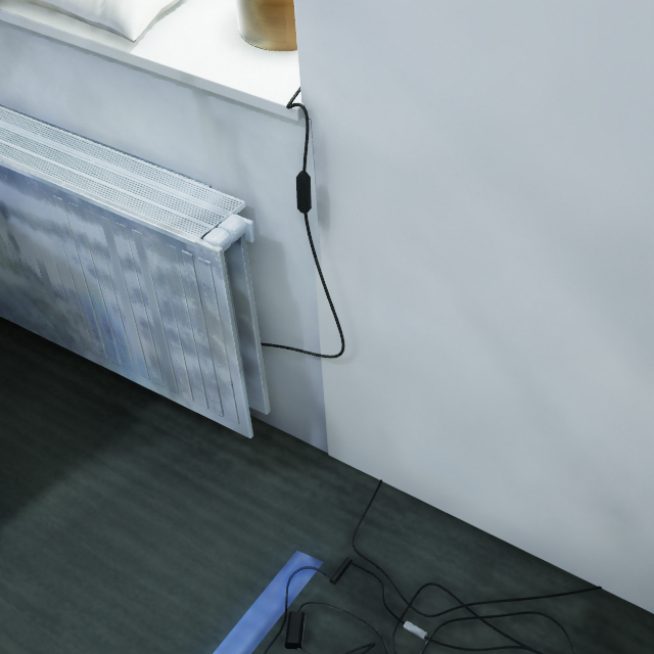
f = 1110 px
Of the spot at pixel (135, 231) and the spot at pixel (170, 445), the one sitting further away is the spot at pixel (170, 445).
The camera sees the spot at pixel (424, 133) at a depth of 140 cm.
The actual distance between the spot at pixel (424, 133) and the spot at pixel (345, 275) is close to 33 cm.
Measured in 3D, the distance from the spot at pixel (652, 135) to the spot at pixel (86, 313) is 109 cm.
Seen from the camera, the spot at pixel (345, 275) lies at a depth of 166 cm.
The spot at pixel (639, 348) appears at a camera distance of 141 cm.
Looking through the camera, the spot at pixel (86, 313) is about 194 cm away.
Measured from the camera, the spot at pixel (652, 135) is 121 cm away.
